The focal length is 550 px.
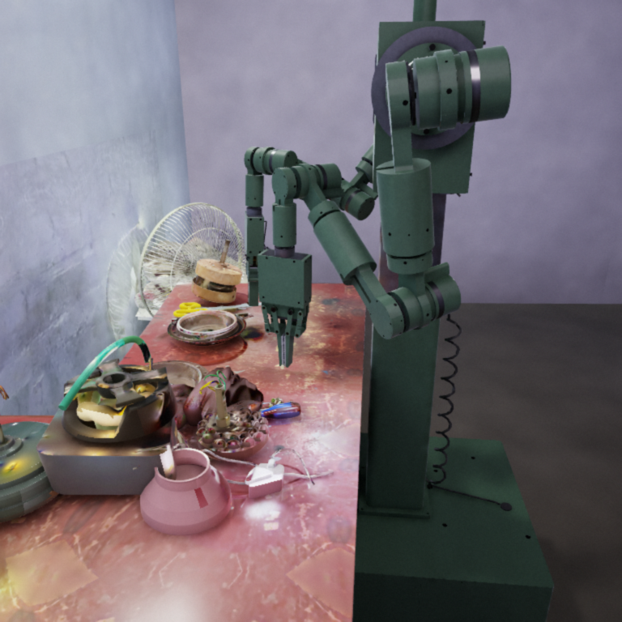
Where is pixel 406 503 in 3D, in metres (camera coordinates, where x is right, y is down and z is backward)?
(0.240, 0.484, -1.389)

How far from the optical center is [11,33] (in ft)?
4.800

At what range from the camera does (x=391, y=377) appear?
1.260 m

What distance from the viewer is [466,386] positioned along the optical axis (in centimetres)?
263.3

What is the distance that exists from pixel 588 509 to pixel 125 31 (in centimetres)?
254.6

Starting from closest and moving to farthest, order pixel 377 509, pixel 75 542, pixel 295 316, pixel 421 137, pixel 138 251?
pixel 75 542, pixel 421 137, pixel 295 316, pixel 377 509, pixel 138 251

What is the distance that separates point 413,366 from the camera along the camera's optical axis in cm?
124.4

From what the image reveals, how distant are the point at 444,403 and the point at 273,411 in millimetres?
1619

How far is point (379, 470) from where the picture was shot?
4.462 feet

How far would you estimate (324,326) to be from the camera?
4.766 feet

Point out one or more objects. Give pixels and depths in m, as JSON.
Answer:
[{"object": "white wire fan guard", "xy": [171, 213], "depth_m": 1.860}, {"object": "motor assembly", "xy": [211, 275], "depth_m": 1.545}, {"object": "round metal dish", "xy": [200, 330], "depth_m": 1.419}, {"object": "pink round container", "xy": [193, 495], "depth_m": 0.778}]

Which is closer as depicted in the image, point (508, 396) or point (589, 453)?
point (589, 453)

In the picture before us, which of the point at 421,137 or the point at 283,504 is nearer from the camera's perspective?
the point at 283,504

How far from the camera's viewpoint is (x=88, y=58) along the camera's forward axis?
1940 millimetres

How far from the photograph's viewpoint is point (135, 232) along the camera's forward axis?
244.8 cm

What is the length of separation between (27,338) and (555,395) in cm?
219.7

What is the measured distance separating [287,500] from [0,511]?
0.405 metres

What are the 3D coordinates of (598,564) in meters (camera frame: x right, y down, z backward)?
(0.858, 0.759, -1.648)
